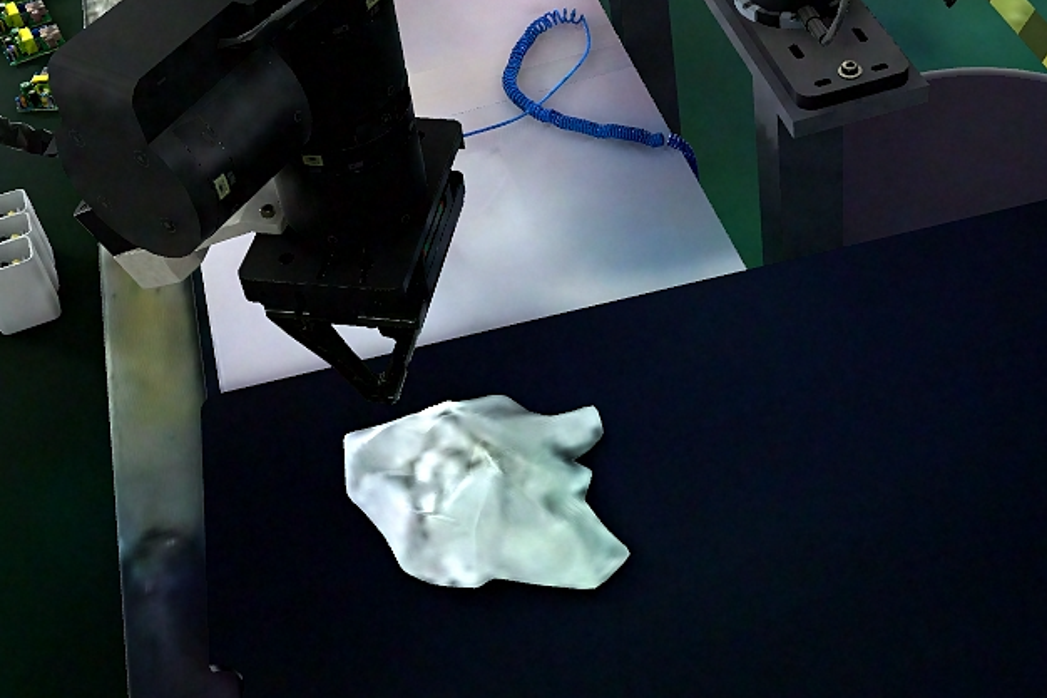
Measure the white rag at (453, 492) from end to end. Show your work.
Physical size ≈ 12.1 cm
Endpoints: (346, 492), (587, 492)
Size in the image = 587 - 346 = 241 px
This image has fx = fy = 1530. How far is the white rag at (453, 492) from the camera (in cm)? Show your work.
Depth = focal length * physical size / size in the image = 1530 * 12.1 / 241 = 76.8 cm
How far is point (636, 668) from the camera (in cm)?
68.1
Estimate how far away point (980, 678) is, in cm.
66.1
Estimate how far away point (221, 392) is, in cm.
83.9
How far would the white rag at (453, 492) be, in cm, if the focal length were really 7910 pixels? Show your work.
Depth = focal length * physical size / size in the image = 7910 * 12.1 / 241 = 397.1 cm
